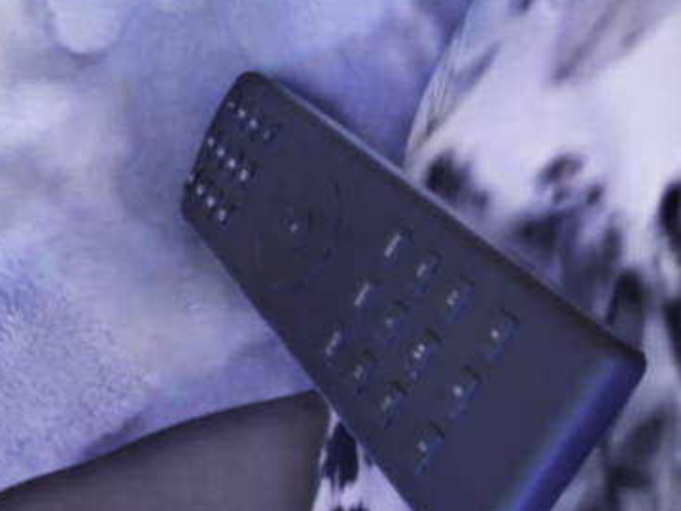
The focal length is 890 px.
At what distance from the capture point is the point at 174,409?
253 mm

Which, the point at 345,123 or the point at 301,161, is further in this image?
the point at 345,123

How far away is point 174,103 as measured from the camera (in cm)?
27.9

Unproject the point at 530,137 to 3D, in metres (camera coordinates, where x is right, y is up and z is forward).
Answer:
(0.043, 0.027, 0.202)

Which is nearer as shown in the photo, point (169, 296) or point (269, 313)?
point (269, 313)

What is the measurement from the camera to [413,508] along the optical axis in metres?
0.168

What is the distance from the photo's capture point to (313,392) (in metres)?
0.265

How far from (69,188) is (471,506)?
17.4 centimetres

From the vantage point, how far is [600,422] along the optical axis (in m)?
0.151

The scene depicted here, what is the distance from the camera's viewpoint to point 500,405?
0.159m

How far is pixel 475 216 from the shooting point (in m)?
0.206

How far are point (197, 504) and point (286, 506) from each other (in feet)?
0.083

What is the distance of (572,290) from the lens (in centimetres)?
17.2

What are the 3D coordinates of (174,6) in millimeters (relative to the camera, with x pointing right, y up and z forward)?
(-52, 78, 280)

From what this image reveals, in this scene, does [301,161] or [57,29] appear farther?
[57,29]

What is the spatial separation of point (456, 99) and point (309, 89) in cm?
5.0

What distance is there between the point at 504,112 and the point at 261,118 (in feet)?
0.239
